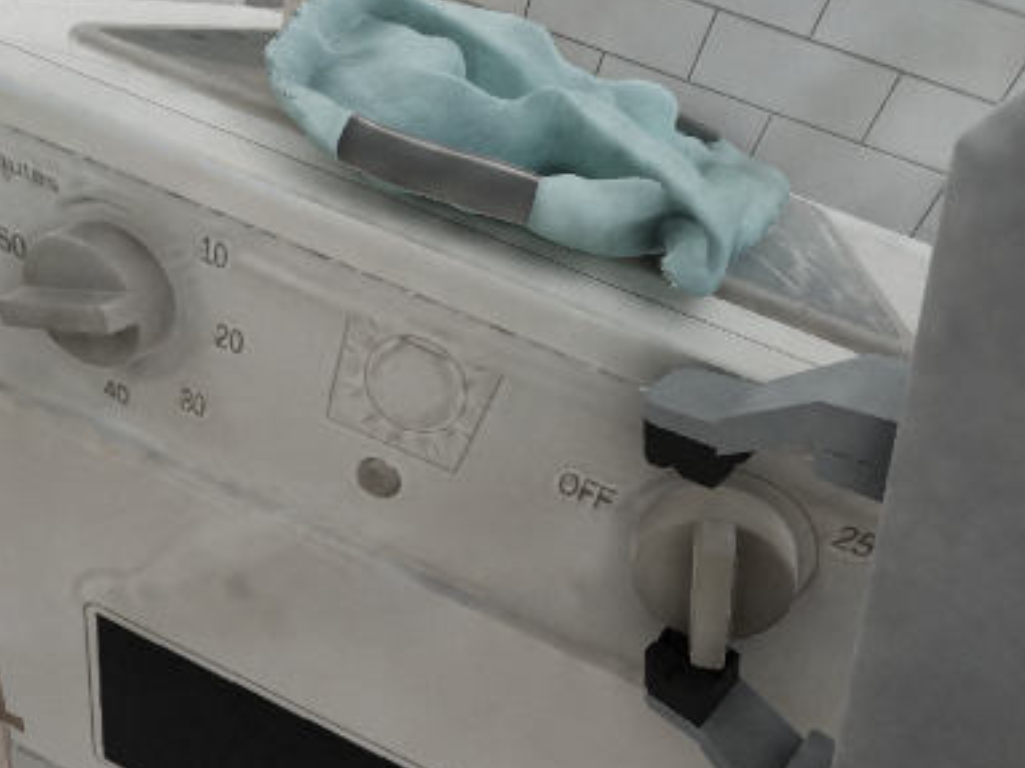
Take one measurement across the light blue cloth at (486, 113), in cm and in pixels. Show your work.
True size ≈ 16.4 cm
Endpoints: (273, 39), (778, 216)
Apparent size = √((778 − 273)² + (216 − 39)²) = 535 px
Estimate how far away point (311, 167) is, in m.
0.169
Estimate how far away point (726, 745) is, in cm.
15.0
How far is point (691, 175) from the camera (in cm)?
15.2
